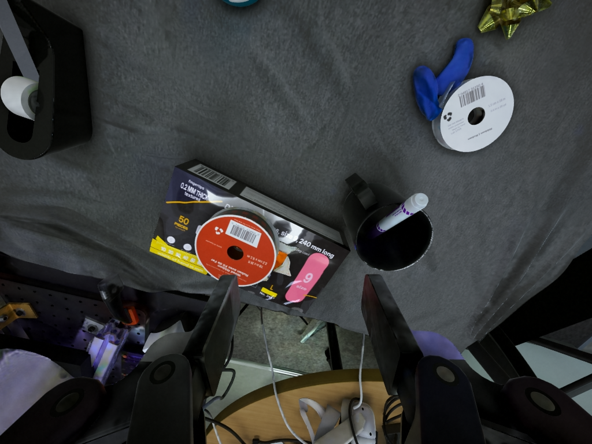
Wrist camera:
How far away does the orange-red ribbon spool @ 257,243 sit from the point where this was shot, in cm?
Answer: 26.6 centimeters
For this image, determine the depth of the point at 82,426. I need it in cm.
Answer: 4.9 centimeters
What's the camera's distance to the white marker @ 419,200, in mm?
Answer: 191 millimeters
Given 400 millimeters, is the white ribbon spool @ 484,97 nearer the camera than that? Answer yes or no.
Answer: Yes
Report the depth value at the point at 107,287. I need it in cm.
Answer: 36.2 centimeters
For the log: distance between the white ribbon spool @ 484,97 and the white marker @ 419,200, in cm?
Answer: 18.5 centimeters
